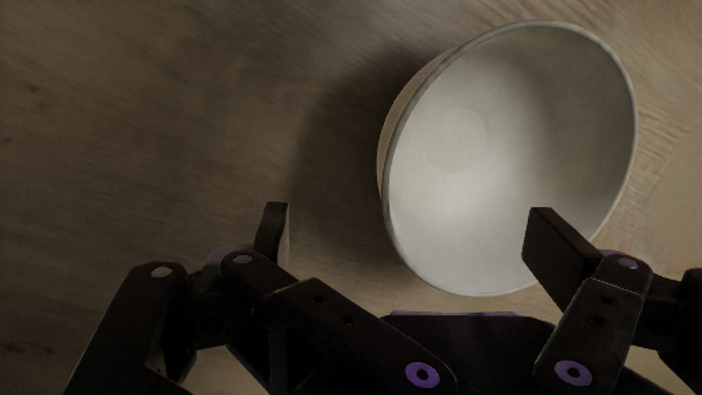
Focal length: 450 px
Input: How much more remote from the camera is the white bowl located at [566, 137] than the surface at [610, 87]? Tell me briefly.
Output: The white bowl located at [566, 137] is 4.2 cm farther back.
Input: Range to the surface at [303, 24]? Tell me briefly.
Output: The depth is 24.6 cm.
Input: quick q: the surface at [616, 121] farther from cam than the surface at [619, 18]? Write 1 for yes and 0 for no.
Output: 0
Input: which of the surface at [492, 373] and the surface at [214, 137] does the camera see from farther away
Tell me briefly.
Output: Looks like the surface at [214, 137].
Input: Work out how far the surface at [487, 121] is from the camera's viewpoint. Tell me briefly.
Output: 29.4 cm from the camera.
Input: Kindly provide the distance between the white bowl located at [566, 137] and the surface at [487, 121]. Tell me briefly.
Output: About 4.9 cm, straight-line.
